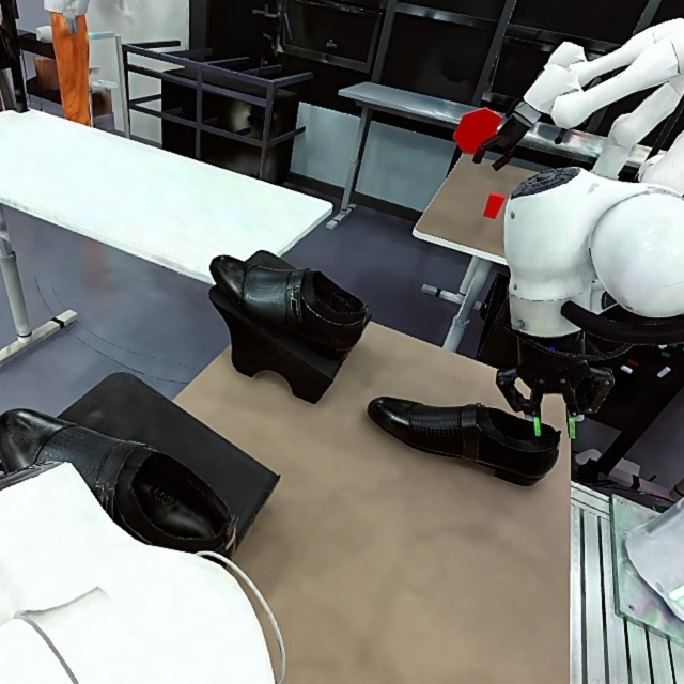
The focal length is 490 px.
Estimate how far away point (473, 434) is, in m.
0.705
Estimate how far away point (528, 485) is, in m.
0.737
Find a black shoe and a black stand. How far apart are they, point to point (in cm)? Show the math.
Black shoe: at (309, 297), depth ≈ 75.9 cm
Black stand: at (284, 348), depth ≈ 78.7 cm
Offset in the image plane ≈ 8.8 cm
Depth offset = 78.7 - 75.9 = 2.8 cm
Total distance = √(offset in the image plane² + depth offset²) = √(8.8² + 2.8²) = 9.2 cm
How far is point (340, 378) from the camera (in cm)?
87.7
